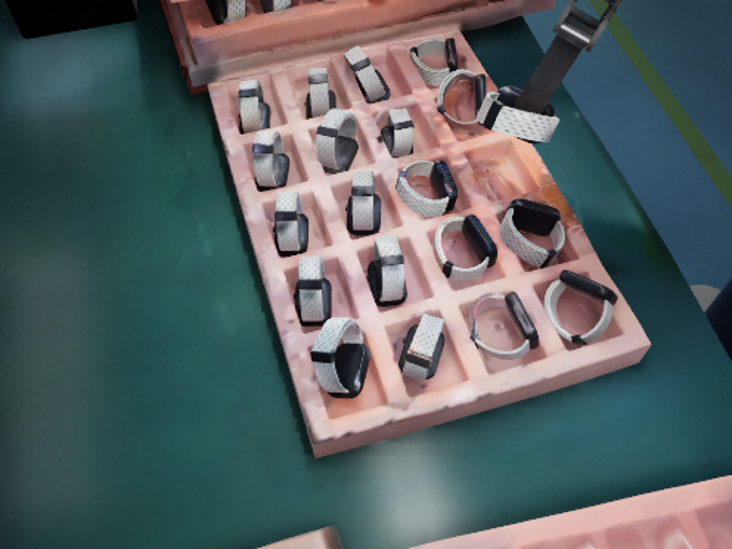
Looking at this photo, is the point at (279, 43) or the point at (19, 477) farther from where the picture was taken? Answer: The point at (279, 43).
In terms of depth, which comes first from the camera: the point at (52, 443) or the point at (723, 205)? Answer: The point at (52, 443).
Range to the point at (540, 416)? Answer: 0.627 m.
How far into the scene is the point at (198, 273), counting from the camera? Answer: 0.721 m.
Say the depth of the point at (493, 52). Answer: 0.909 m.
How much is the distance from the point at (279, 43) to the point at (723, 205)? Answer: 1.324 m.
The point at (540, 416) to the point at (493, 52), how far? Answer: 0.504 m.
